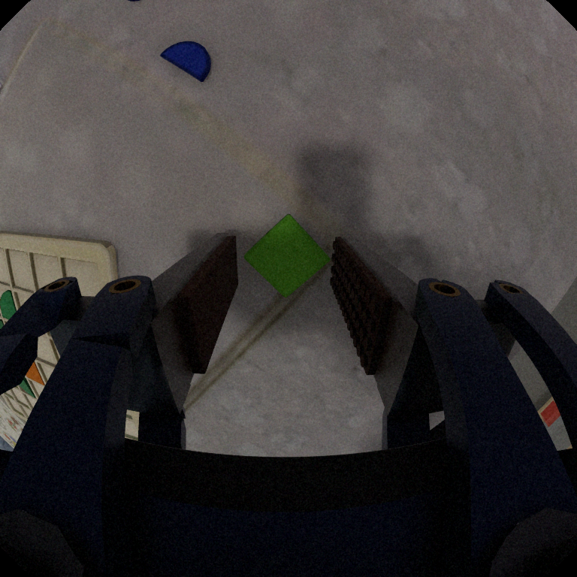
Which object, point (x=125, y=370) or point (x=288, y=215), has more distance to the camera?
point (x=288, y=215)

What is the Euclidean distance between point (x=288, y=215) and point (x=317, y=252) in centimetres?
2 cm

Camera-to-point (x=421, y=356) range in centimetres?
4 cm

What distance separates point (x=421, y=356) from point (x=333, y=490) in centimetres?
3 cm

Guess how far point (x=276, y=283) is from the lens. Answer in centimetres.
11 cm

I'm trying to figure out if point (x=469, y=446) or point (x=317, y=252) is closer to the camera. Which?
point (x=469, y=446)

